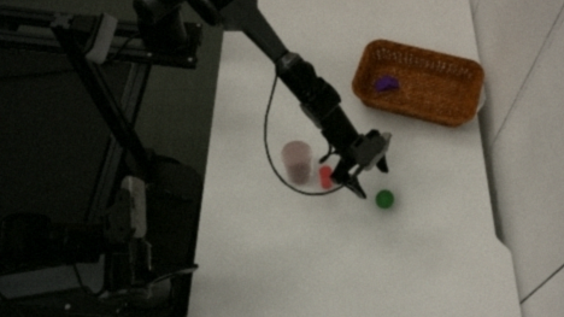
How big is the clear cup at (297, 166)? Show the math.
Physical size ~ 10.0 cm
Edges: (297, 141), (297, 185)
Apparent size = 185 - 141 = 44 px
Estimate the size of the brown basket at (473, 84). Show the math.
Physical size ~ 29.8 cm
Edges: (357, 68), (479, 98)
Apparent size = sqrt((479 - 357)**2 + (98 - 68)**2) = 126 px
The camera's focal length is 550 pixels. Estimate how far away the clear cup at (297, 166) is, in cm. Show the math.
Distance from the camera = focal length * physical size / apparent size = 550 * 10.0 / 44 = 125.0 cm
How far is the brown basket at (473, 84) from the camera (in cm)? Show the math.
Distance from the camera = focal length * physical size / apparent size = 550 * 29.8 / 126 = 130.1 cm
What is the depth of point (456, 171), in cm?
125.6
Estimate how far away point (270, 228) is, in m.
1.179
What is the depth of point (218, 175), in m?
1.238
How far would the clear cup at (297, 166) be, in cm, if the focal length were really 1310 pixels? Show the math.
Distance from the camera = focal length * physical size / apparent size = 1310 * 10.0 / 44 = 297.7 cm
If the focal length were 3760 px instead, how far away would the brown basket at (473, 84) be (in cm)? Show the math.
Distance from the camera = focal length * physical size / apparent size = 3760 * 29.8 / 126 = 889.3 cm
